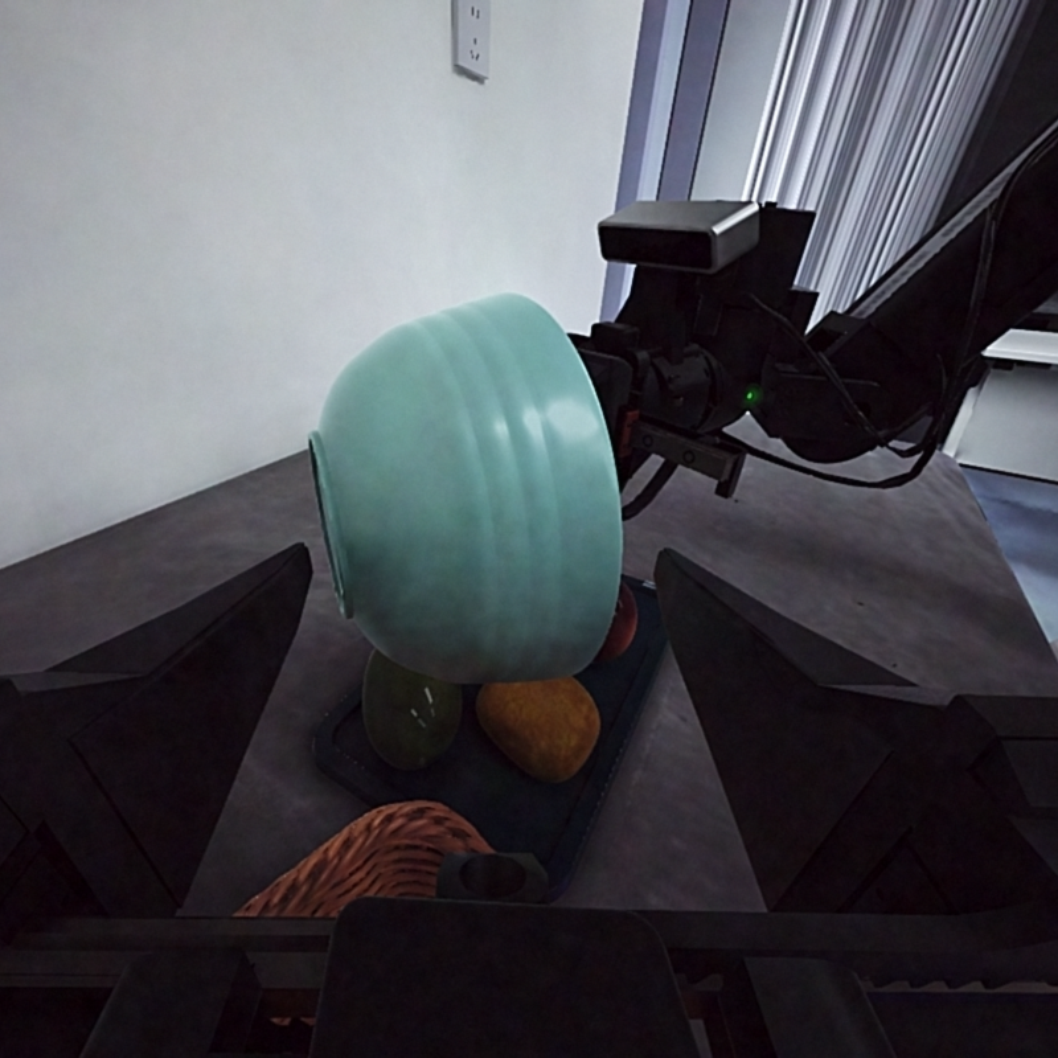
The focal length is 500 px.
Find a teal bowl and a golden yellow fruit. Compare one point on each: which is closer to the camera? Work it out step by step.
Teal bowl: pixel (471, 482), depth ~ 10.4 cm
Golden yellow fruit: pixel (538, 729), depth ~ 26.0 cm
Depths: 10.4 < 26.0
Closer to the camera: teal bowl
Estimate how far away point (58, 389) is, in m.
0.433
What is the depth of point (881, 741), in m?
0.067
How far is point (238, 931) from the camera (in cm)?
5.8
